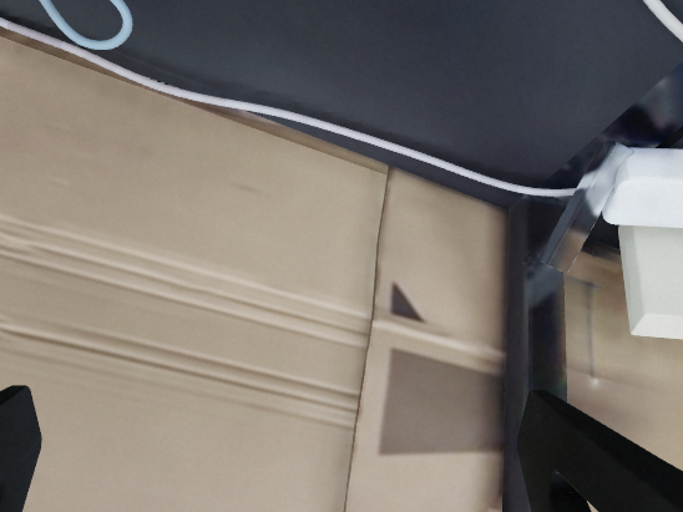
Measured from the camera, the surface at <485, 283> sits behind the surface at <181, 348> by 9.1 centimetres.
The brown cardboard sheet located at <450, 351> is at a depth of 48.5 centimetres.
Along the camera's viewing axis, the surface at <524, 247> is 52.4 centimetres out.
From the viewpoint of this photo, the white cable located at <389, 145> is 49.9 centimetres away.
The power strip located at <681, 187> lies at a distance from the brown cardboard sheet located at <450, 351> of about 21.4 centimetres.
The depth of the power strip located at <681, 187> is 46.5 centimetres.
